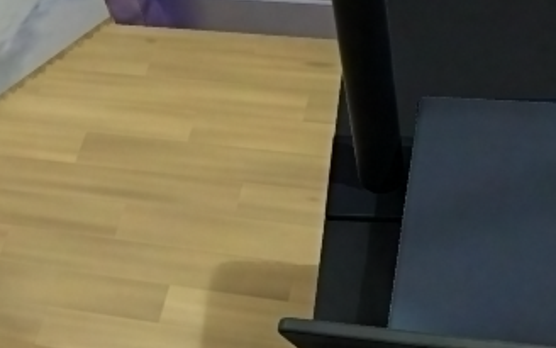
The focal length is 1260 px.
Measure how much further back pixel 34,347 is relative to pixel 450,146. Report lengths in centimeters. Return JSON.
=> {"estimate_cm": 102}
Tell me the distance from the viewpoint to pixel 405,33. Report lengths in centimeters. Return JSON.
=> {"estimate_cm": 110}
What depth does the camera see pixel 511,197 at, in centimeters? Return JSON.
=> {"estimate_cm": 86}
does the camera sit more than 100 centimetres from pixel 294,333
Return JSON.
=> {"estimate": false}
